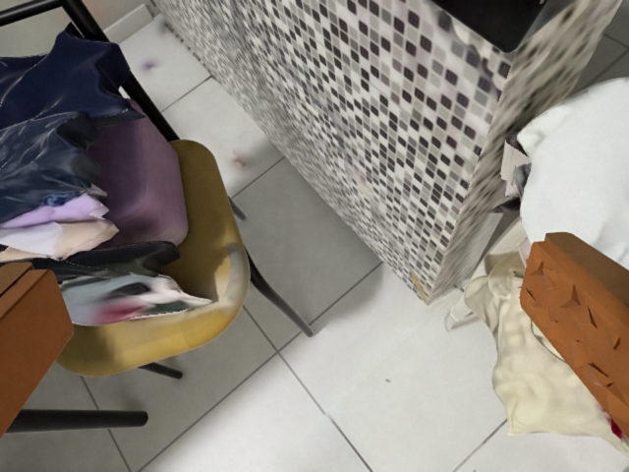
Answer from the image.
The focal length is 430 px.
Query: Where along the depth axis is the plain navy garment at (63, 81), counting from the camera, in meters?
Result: The z-distance from the camera to the plain navy garment at (63, 81) is 0.524 m.
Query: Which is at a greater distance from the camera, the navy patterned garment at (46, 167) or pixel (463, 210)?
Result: From the camera's viewpoint, the farther of the navy patterned garment at (46, 167) and pixel (463, 210) is pixel (463, 210).
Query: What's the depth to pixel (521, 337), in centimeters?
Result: The z-distance from the camera to pixel (521, 337) is 60.2 cm.
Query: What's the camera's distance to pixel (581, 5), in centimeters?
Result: Along the camera's viewing axis, pixel (581, 5) is 34.5 cm out.
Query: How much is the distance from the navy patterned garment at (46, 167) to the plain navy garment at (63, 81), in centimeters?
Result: The vector from the navy patterned garment at (46, 167) to the plain navy garment at (63, 81) has a length of 16.3 cm.
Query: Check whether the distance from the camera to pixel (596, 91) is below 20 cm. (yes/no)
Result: no
